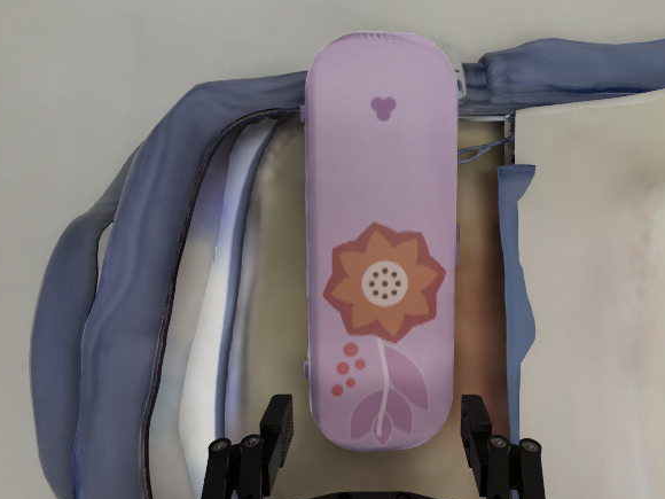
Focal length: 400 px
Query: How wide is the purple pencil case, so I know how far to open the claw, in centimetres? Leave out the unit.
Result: 8.0
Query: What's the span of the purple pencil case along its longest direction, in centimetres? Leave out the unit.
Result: 21.9
